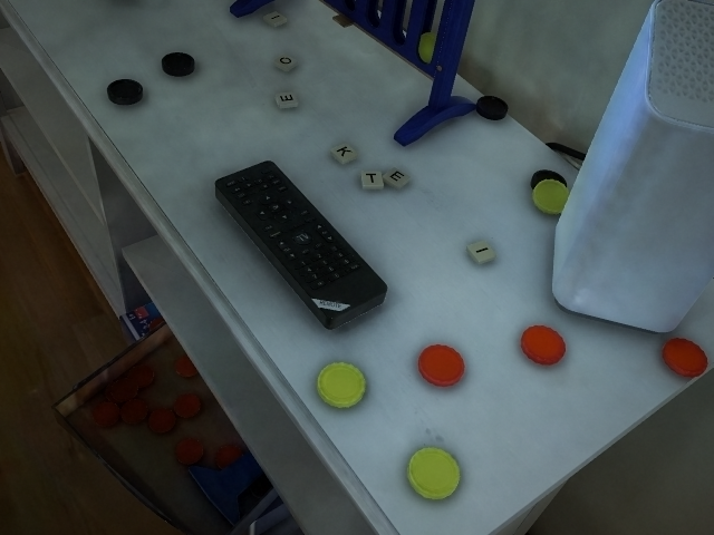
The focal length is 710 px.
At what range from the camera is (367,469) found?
446 mm

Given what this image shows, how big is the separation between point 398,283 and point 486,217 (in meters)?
0.11

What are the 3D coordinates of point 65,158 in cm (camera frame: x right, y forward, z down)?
(-42.6, 104.4, -15.9)

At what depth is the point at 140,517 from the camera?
102.4 cm

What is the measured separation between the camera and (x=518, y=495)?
446mm

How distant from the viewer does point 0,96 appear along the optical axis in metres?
1.30

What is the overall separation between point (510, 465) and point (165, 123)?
0.42 meters

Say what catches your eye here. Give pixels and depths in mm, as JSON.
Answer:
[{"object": "blue token holder", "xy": [440, 108], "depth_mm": 669}, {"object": "black remote control", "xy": [309, 260], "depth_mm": 519}, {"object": "black token", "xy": [128, 93], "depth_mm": 656}, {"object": "red token", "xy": [437, 367], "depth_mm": 497}]

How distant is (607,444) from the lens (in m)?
0.48

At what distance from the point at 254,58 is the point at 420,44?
0.18 meters

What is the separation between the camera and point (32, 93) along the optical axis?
1.13 meters

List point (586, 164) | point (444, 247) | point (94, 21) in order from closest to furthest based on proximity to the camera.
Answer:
1. point (586, 164)
2. point (444, 247)
3. point (94, 21)

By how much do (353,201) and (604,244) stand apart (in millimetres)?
213

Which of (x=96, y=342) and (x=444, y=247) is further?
(x=96, y=342)

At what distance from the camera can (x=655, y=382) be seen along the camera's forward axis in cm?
51.7

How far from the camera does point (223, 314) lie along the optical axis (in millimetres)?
521

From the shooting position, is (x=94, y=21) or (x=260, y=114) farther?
(x=94, y=21)

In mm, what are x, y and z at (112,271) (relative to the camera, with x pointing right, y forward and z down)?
(-385, 1123, 6)
